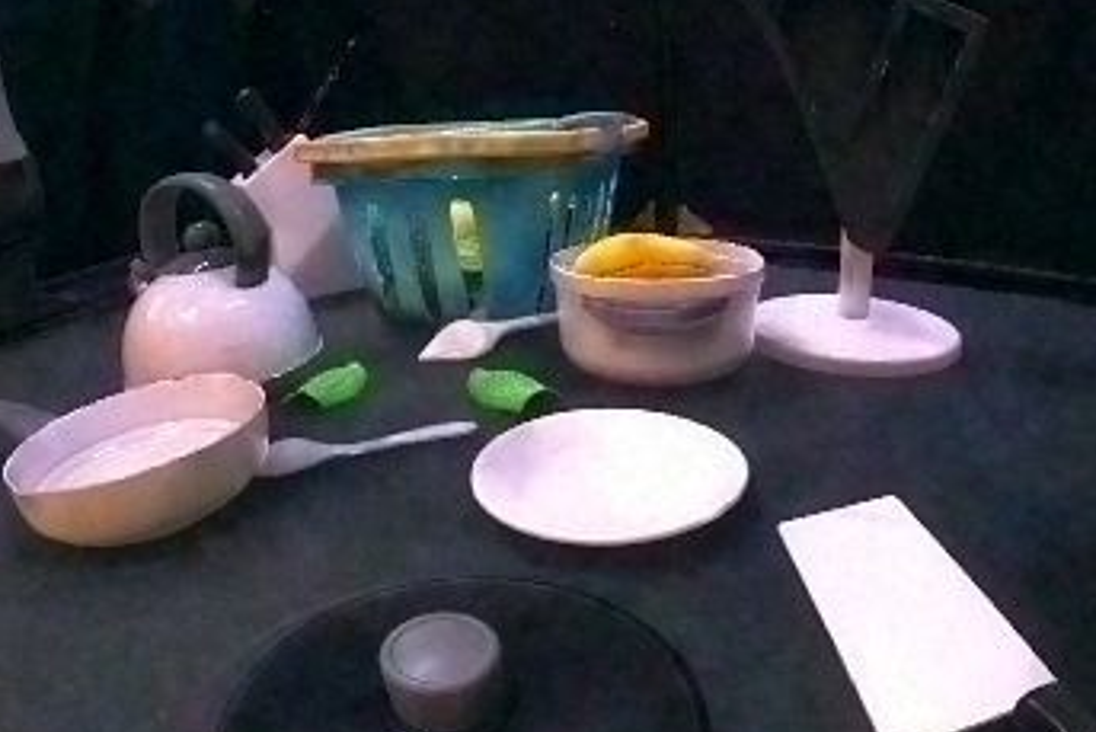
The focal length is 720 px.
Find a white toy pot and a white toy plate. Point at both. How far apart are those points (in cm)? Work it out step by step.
White toy pot: at (679, 340), depth ≈ 33.9 cm
White toy plate: at (624, 455), depth ≈ 28.5 cm
Difference across the image ≈ 5.7 cm
Depth difference = 33.9 - 28.5 = 5.4 cm
Distance = √(difference across the image² + depth difference²) = √(5.7² + 5.4²) = 7.9 cm
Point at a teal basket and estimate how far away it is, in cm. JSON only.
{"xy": [506, 231], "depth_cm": 40.8}
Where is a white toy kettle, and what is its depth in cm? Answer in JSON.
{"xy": [250, 340], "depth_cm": 35.0}
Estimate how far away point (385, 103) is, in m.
0.806
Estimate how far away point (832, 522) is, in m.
0.226
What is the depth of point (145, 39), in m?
0.733
